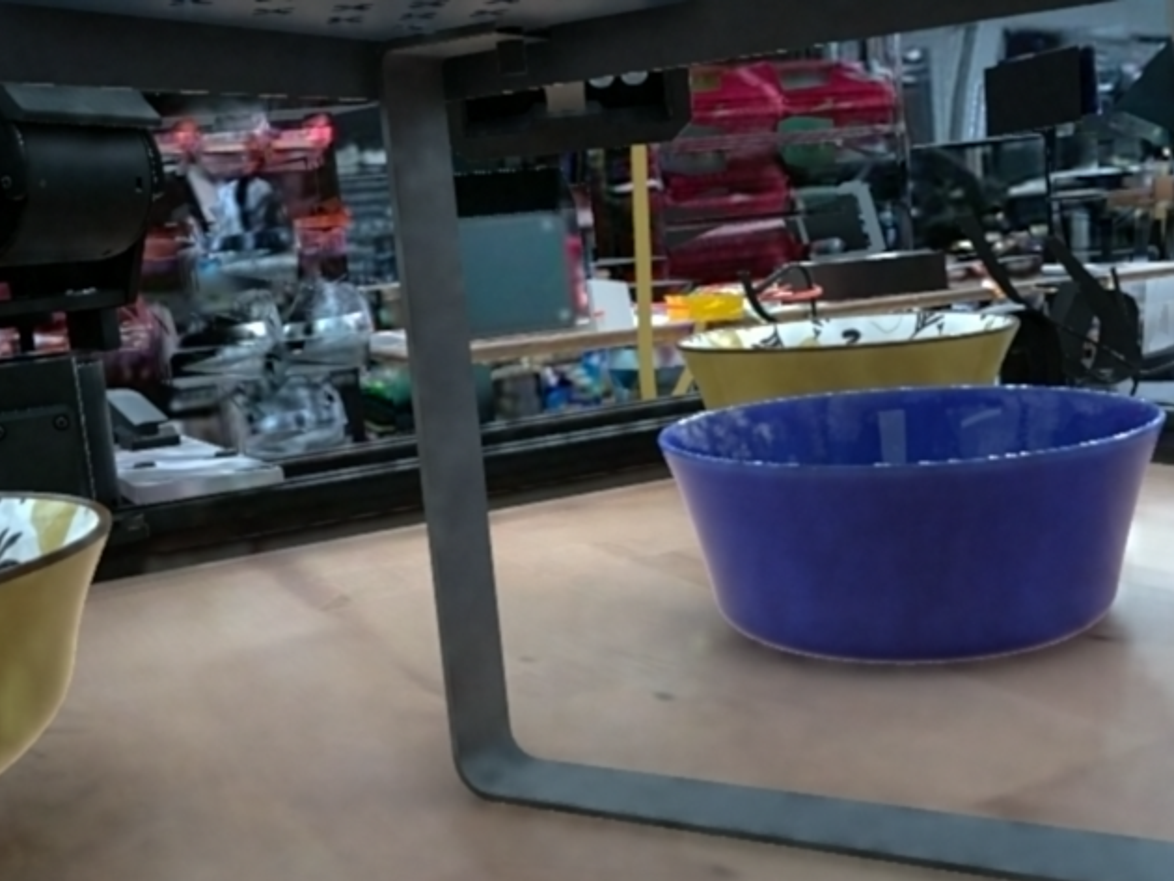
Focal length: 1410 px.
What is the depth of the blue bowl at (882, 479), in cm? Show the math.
Actual span ~ 9.7 cm
Opposite edges: (695, 533), (1132, 517)
Span in pixels = sqrt((1132 - 695)**2 + (533 - 517)**2) = 437 px
Depth = focal length * actual span / span in pixels = 1410 * 9.7 / 437 = 31.3 cm
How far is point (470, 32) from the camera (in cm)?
22.7
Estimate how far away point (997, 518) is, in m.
0.292
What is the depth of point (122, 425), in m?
0.626
